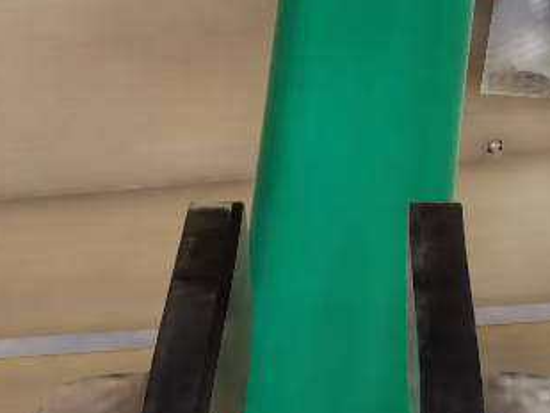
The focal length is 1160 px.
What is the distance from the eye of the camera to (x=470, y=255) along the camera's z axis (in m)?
0.38

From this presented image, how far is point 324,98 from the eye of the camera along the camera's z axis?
0.845ft

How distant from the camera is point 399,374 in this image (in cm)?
24.9

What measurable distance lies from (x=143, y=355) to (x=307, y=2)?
0.353 ft

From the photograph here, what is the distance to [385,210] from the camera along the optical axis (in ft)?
0.83

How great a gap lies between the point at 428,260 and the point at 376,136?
12.3cm

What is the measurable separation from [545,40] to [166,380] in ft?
0.83

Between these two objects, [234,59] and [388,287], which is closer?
[388,287]

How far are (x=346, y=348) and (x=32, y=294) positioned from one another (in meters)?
0.19

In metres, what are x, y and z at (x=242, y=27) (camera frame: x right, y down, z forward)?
(-0.010, -0.057, 0.373)

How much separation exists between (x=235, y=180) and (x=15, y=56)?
9.0 centimetres

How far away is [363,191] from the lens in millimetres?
253

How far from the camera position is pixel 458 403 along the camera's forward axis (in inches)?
4.64

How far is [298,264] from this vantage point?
0.25 metres

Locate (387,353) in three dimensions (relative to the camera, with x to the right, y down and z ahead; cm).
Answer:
(2.4, 3.2, 24.8)

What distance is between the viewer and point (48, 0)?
372 mm

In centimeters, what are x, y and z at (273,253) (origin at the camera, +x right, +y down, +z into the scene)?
(0.0, 1.0, 25.6)

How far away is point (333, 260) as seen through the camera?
0.25m
